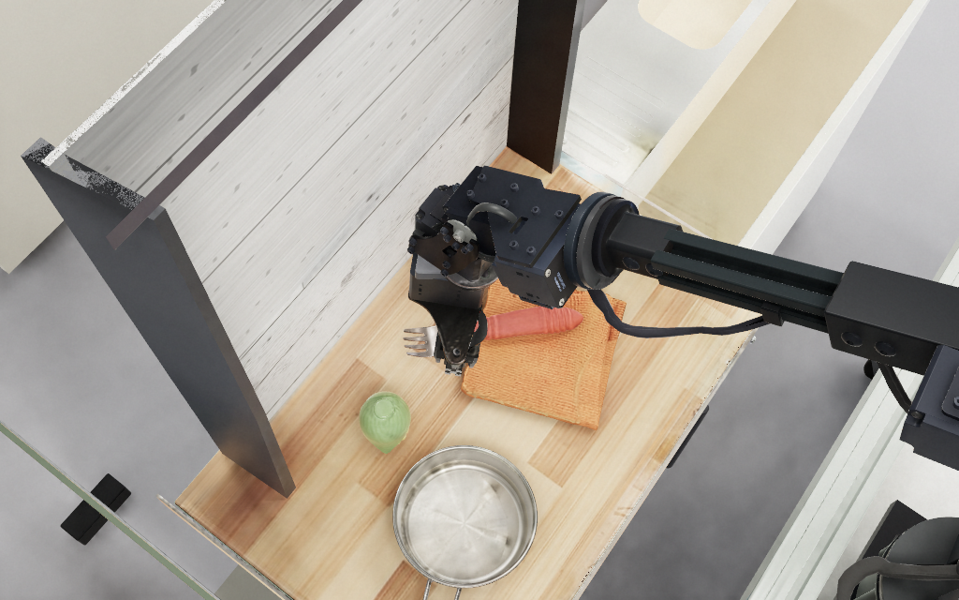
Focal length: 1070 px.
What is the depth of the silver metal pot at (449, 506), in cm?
71.3
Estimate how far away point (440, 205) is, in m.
0.597
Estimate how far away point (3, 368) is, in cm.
132.6
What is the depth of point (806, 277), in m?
0.460
